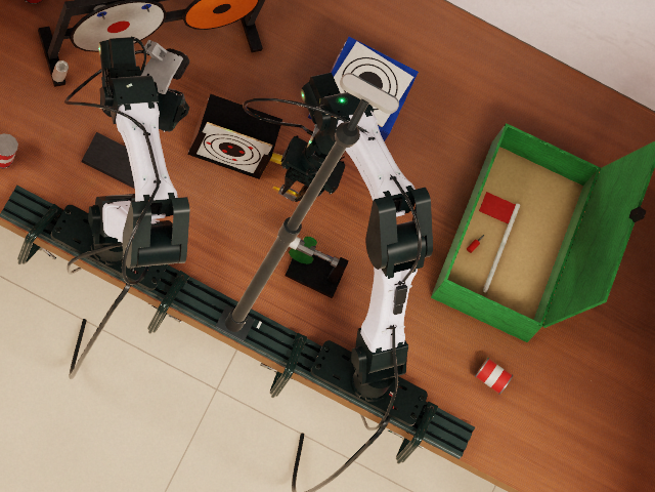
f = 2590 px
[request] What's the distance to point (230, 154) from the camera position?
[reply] 4.52 m
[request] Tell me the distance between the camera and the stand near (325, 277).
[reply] 4.52 m
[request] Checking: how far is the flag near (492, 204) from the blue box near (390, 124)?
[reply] 0.25 m
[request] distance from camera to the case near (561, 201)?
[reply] 4.70 m
